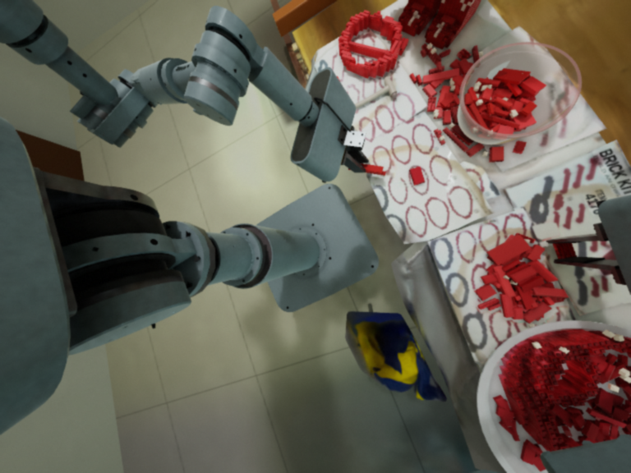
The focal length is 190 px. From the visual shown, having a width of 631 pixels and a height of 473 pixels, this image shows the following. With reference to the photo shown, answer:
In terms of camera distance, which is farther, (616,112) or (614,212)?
(616,112)

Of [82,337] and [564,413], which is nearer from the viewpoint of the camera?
[82,337]

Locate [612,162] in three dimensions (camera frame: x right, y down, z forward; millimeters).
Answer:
(581, -145, 373)

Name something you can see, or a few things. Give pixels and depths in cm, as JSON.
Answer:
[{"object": "white template sheet", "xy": [467, 271], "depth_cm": 42.3}, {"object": "red brick", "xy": [502, 75], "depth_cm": 39.2}]

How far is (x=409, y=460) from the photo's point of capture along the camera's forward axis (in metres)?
1.115

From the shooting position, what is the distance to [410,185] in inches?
18.11

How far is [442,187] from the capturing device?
1.456 feet

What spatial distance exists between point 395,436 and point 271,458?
86.1cm

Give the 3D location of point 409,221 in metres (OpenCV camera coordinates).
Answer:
(0.225, -0.036, 0.456)

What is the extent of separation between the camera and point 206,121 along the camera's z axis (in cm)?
158.7

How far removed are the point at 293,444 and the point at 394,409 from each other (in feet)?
2.384

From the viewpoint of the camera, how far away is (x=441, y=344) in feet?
1.704

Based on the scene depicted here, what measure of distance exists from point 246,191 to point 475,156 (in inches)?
53.94

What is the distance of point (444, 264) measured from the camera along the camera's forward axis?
1.424ft

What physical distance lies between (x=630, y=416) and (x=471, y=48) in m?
0.786

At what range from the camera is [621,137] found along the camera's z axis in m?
0.627

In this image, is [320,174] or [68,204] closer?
[68,204]

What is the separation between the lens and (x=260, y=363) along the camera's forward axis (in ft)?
4.462
